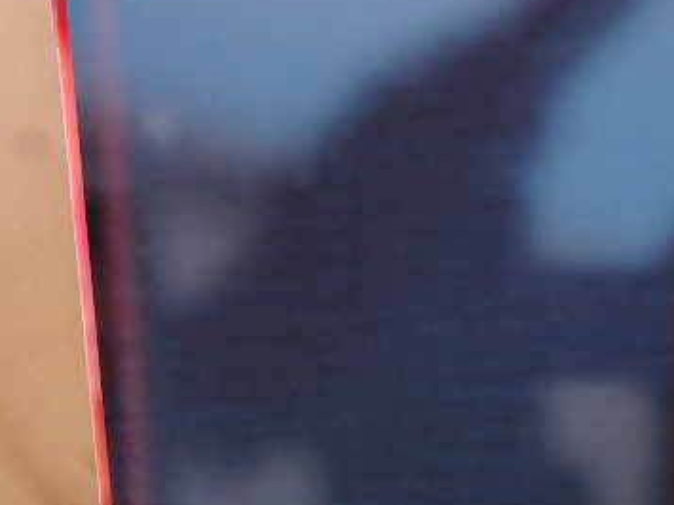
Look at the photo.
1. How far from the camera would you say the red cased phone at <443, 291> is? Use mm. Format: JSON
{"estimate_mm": 103}
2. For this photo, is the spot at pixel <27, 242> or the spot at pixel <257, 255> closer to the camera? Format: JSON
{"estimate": "spot at pixel <257, 255>"}
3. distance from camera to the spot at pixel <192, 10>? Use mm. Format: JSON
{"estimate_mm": 96}
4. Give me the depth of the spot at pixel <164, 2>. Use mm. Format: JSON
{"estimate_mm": 96}
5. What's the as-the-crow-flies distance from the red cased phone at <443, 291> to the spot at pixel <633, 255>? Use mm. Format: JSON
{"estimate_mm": 22}
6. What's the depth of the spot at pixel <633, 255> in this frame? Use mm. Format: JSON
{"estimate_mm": 100}
